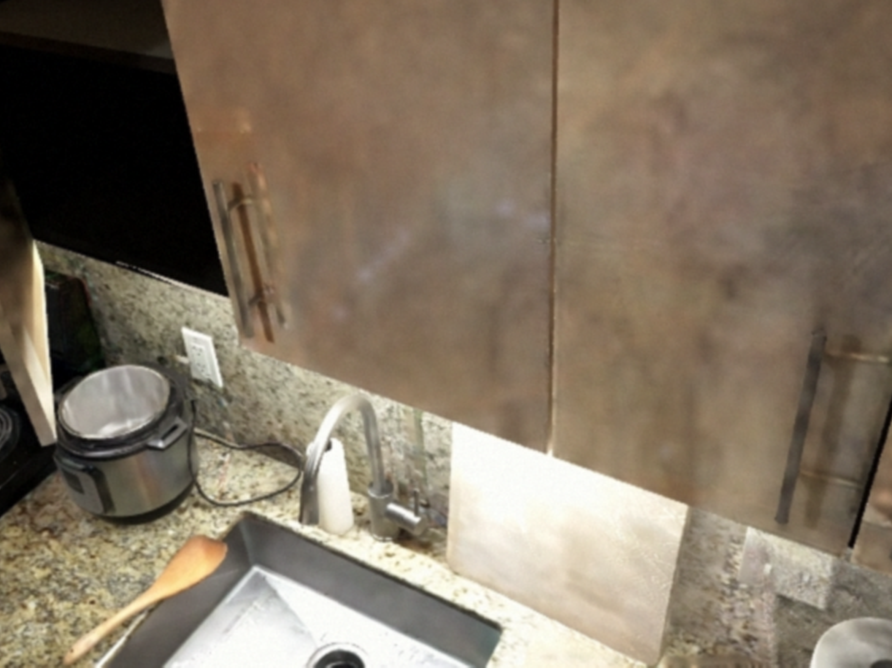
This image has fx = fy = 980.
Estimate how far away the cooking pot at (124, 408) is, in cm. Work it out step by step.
Real size ~ 19.8 cm
Edge pixels: (65, 427), (165, 377)
Size in pixels = sqrt((165 - 65)**2 + (427 - 377)**2) = 112 px
Distance = focal length * real size / size in pixels = 980 * 19.8 / 112 = 173.2 cm
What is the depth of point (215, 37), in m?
0.916
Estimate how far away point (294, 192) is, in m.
0.973
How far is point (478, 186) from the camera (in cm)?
83.4
